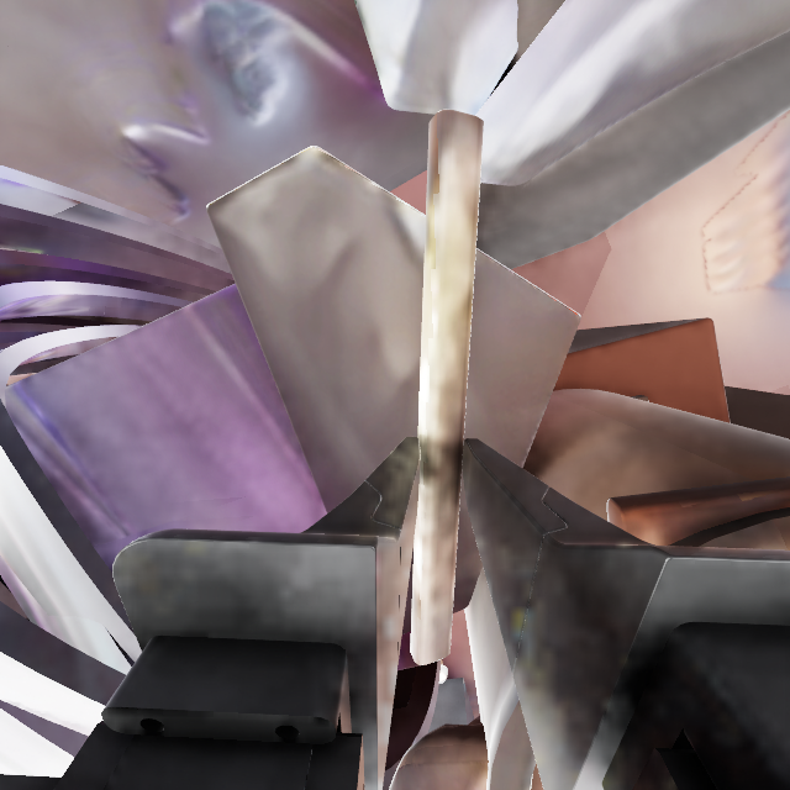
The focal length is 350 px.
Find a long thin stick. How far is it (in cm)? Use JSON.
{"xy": [453, 154], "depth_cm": 8.8}
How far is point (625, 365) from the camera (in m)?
0.307
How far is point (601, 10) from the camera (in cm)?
13.6
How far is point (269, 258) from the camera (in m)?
0.133
